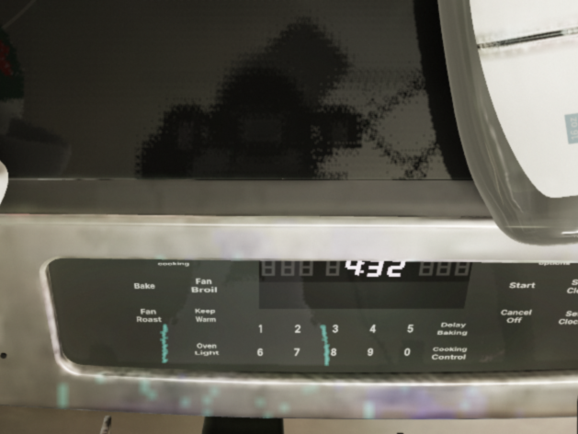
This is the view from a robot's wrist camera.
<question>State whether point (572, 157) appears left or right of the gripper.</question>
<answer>right</answer>
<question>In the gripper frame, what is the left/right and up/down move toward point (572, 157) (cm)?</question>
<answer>11.2 right and 4.3 up</answer>
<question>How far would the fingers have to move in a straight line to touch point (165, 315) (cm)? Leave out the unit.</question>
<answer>26.3</answer>
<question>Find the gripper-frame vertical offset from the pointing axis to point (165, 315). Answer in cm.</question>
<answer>3.3 down</answer>
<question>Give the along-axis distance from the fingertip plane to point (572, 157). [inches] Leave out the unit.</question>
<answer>6.5</answer>
